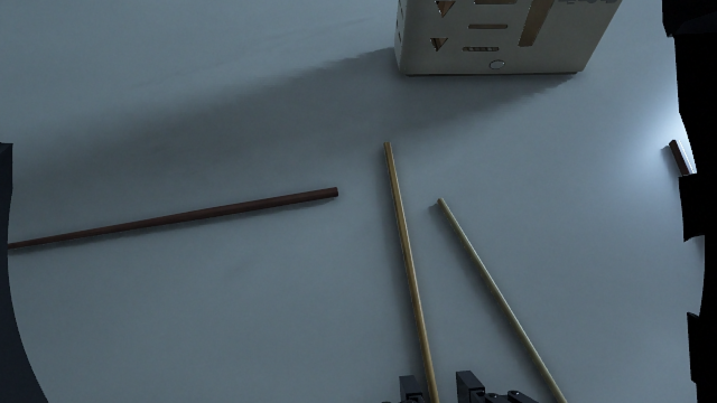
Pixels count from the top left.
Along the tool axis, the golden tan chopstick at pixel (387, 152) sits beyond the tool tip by 120 mm.
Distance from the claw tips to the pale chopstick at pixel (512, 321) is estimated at 74 mm.
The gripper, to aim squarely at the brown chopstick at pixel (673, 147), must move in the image up.
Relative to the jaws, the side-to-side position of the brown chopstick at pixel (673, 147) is 249 mm right.
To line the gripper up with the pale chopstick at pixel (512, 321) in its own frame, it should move 59 mm right and 25 mm up.
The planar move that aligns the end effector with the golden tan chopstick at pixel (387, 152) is 10 mm left and 149 mm up.
